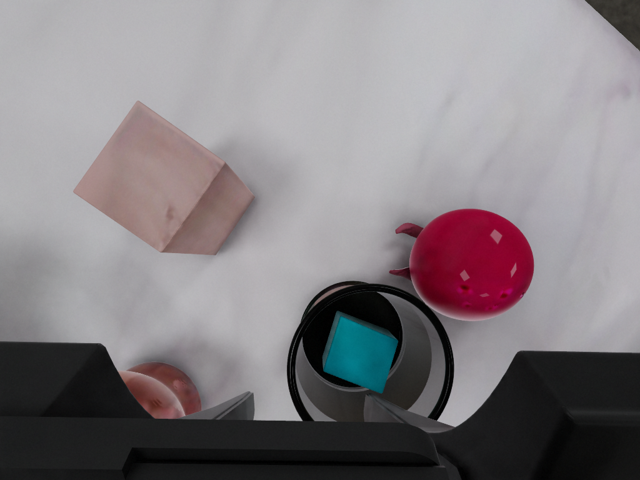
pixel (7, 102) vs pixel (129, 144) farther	Pixel (7, 102)
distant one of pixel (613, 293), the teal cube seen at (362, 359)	Pixel (613, 293)
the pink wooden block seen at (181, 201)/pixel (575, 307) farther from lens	Pixel (575, 307)
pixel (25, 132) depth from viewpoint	302 mm
